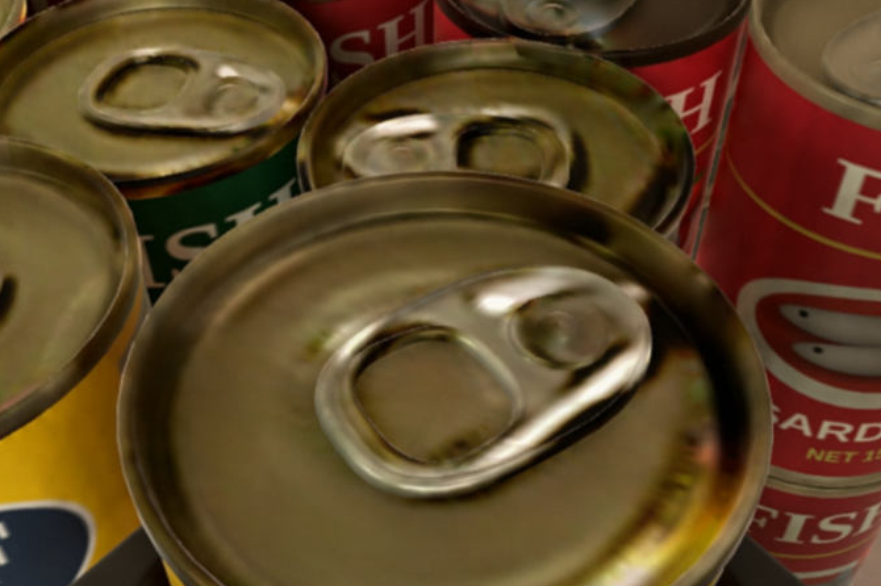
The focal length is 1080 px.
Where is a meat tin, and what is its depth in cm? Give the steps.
Location: (468, 428)
Endpoints: (117, 432), (773, 432)
Apparent span = 773 - 117 = 656 px
True span ≈ 5.2 cm
Depth = focal length * true span / apparent span = 1080 * 5.2 / 656 = 8.6 cm
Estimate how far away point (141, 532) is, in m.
0.10
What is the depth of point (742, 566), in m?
0.10
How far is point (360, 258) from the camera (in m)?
0.10
